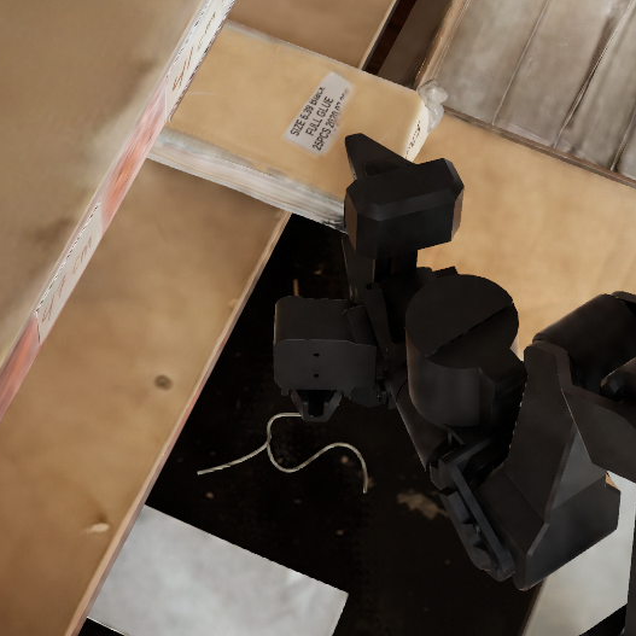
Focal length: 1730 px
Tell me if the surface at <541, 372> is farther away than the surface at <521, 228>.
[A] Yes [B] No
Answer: B
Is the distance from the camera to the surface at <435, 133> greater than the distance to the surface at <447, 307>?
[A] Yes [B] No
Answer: A
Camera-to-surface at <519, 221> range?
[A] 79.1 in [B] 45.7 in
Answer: B
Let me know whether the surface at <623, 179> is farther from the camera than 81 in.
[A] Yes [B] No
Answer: B
